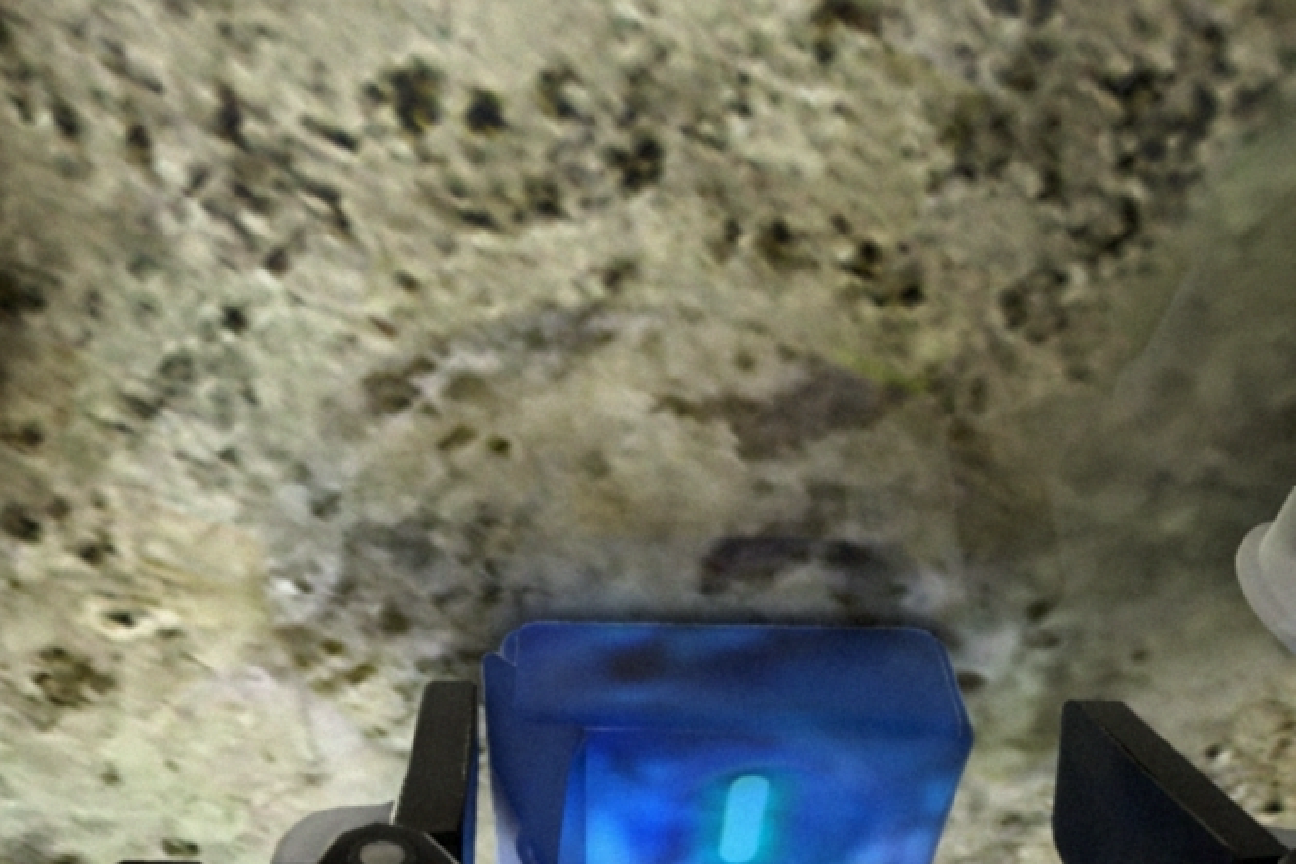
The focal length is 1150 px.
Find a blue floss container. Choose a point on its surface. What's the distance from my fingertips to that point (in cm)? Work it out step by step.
Where the fingertips would meet: at (754, 720), depth ≈ 16.0 cm
Blue floss container: at (744, 732), depth ≈ 14.2 cm
Forward = object depth - fingertip depth = 14.2 - 16.0 = -1.8 cm
Right of the fingertips ≈ -0.4 cm
Down from the fingertips ≈ -0.4 cm
Distance = sqrt(forward^2 + right^2 + down^2) = sqrt((-1.8)^2 + (-0.4)^2 + (-0.4)^2) = 1.9 cm
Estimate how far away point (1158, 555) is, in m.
0.148
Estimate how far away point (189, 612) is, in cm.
15.8
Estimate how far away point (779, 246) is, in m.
0.124
